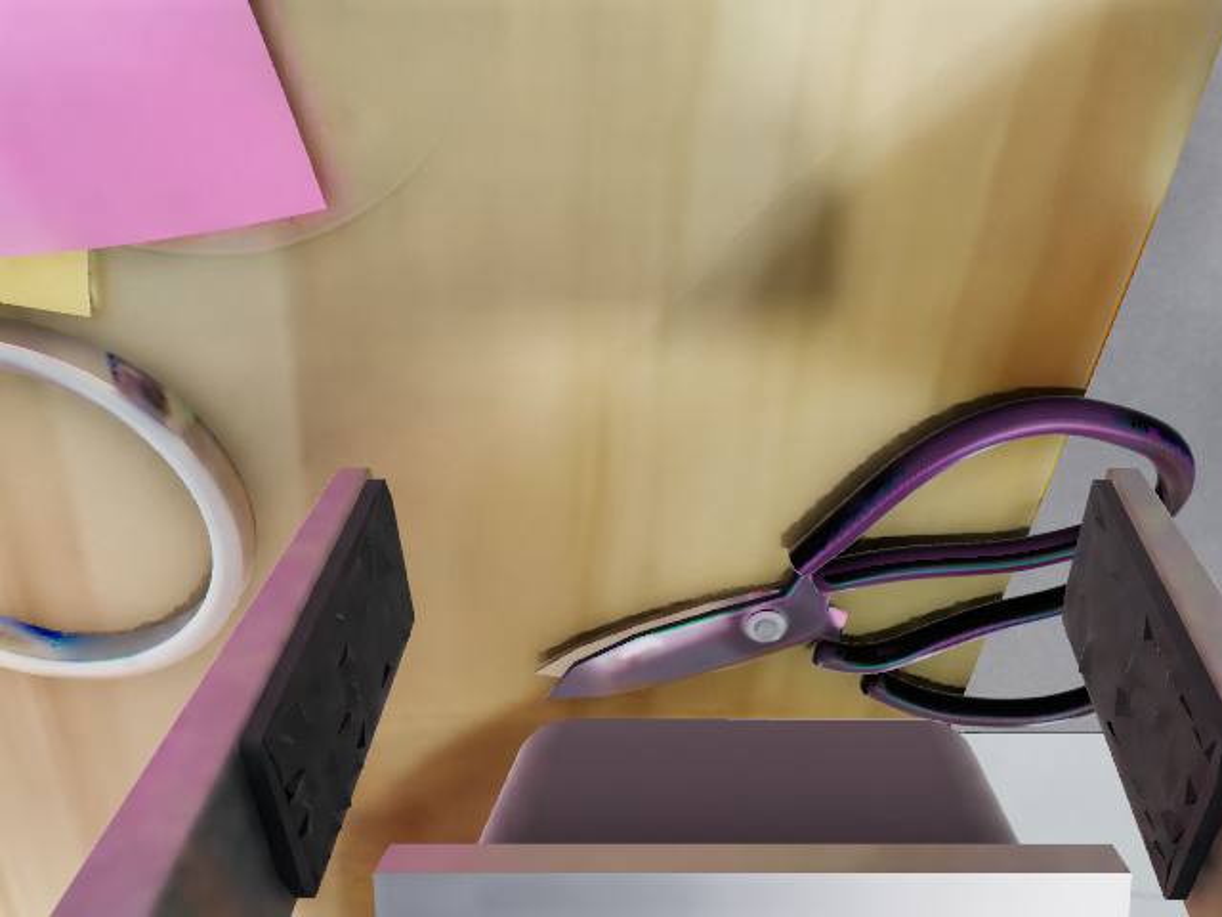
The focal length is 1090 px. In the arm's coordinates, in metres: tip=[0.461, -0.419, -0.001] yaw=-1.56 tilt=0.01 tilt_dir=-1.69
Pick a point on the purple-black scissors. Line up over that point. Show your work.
Purple-black scissors: pixel (623, 656)
Where the gripper would land: (734, 281)
Gap right in the image ≈ -0.026 m
Gap up in the image ≈ -0.094 m
Image right, in the arm's axes = (cos(yaw), sin(yaw)) = (cos(-1.56), sin(-1.56)) = (0.011, -1.000)
Image up, in the arm's axes = (-sin(yaw), cos(yaw)) = (1.000, 0.011)
Move = gap right × image right + gap up × image up = -0.026 × (0.011, -1.000) + (-0.094) × (1.000, 0.011) = (-0.094, 0.025) m
Goal = tip + move = (0.461, -0.419) + (-0.094, 0.025) = (0.367, -0.394) m
Length of the move = √((-0.094)² + 0.025²) = 0.097 m
Lined up before the move (within 0.02 m)? 0.097 ≥ 0.02, so no
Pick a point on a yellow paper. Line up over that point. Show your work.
Yellow paper: pixel (65, 287)
Where the gripper would land: (734, 281)
Gap right in the image ≈ -0.128 m
Gap up in the image ≈ 0.000 m
Image right, in the arm's axes = (cos(yaw), sin(yaw)) = (cos(-1.56), sin(-1.56)) = (0.011, -1.000)
Image up, in the arm's axes = (-sin(yaw), cos(yaw)) = (1.000, 0.011)
Move = gap right × image right + gap up × image up = -0.128 × (0.011, -1.000) + 0.000 × (1.000, 0.011) = (-0.001, 0.128) m
Goal = tip + move = (0.461, -0.419) + (-0.001, 0.128) = (0.460, -0.291) m
Length of the move = √((-0.001)² + 0.128²) = 0.128 m
Lined up before the move (within 0.02 m)? 0.128 ≥ 0.02, so no
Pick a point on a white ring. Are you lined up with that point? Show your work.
White ring: pixel (174, 640)
Where the gripper would land: (734, 281)
Gap right in the image ≈ -0.129 m
Gap up in the image ≈ -0.086 m
Image right, in the arm's axes = (cos(yaw), sin(yaw)) = (cos(-1.56), sin(-1.56)) = (0.011, -1.000)
Image up, in the arm's axes = (-sin(yaw), cos(yaw)) = (1.000, 0.011)
Move = gap right × image right + gap up × image up = -0.129 × (0.011, -1.000) + (-0.086) × (1.000, 0.011) = (-0.087, 0.128) m
Goal = tip + move = (0.461, -0.419) + (-0.087, 0.128) = (0.374, -0.291) m
Length of the move = √((-0.087)² + 0.128²) = 0.155 m
Lined up (within 0.02 m)? 0.155 ≥ 0.02, so no
